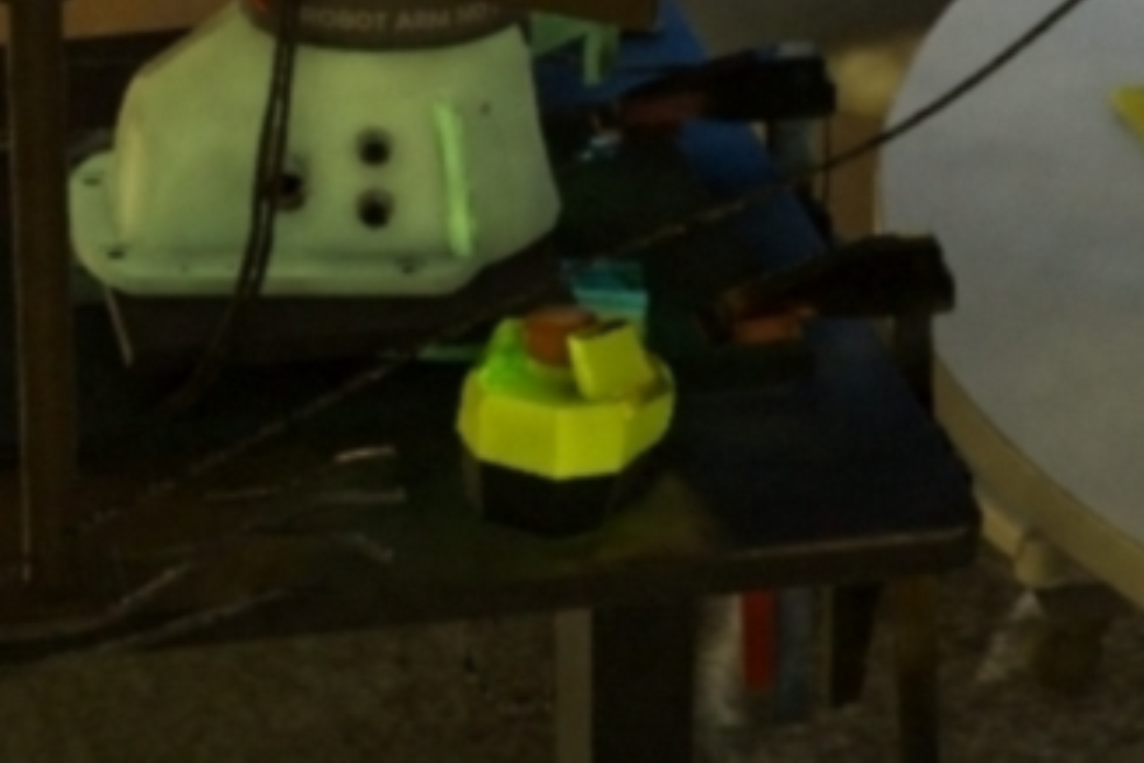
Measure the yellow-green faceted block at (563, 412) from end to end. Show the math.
Physical size ~ 9.9 cm
Edges: (527, 531), (594, 312)
Size in the image = sqrt((594 - 527)**2 + (531 - 312)**2) = 229 px
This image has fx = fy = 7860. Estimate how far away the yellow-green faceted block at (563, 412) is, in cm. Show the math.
Depth = focal length * physical size / size in the image = 7860 * 9.9 / 229 = 339.8 cm
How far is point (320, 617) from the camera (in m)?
3.341
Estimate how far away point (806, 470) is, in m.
3.455
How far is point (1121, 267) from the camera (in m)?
3.839
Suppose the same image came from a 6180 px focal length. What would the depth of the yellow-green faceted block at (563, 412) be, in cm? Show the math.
Depth = focal length * physical size / size in the image = 6180 * 9.9 / 229 = 267.2 cm
